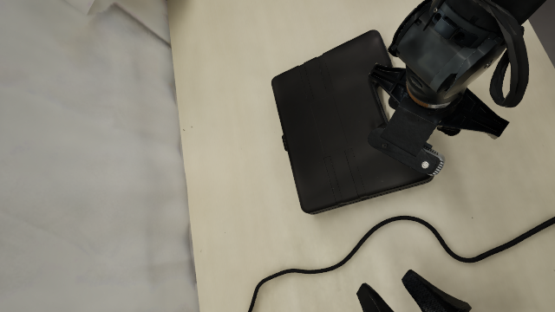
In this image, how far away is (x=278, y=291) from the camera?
579 millimetres

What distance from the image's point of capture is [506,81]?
477 mm

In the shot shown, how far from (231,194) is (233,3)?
467mm

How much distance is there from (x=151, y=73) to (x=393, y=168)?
0.612 m

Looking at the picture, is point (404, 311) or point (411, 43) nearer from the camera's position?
point (411, 43)

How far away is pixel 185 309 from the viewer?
0.629 metres

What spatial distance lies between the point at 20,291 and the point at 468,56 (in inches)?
22.10

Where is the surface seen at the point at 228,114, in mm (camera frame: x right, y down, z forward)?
(-111, -93, 710)

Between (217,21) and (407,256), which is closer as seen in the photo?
(407,256)

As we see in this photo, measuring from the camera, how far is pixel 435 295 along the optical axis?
0.364m

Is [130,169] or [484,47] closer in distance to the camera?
[484,47]

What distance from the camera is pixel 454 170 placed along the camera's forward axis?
0.486 metres

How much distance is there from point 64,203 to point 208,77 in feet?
1.350

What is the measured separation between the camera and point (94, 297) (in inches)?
19.20

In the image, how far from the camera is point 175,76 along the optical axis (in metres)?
0.813

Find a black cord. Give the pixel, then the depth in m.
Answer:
(504, 247), 0.435 m

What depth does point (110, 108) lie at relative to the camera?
620mm

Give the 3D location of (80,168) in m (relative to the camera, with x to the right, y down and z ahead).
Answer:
(-0.331, 0.021, 0.527)
